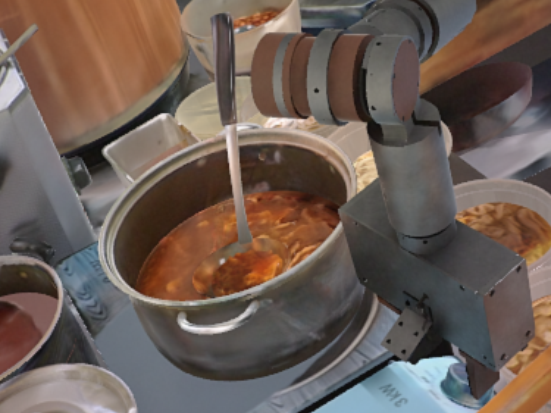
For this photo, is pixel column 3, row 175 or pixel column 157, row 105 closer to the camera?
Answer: Pixel column 3, row 175.
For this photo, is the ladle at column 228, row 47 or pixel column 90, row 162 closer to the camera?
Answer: The ladle at column 228, row 47.
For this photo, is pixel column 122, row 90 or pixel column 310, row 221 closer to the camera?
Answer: Pixel column 310, row 221.
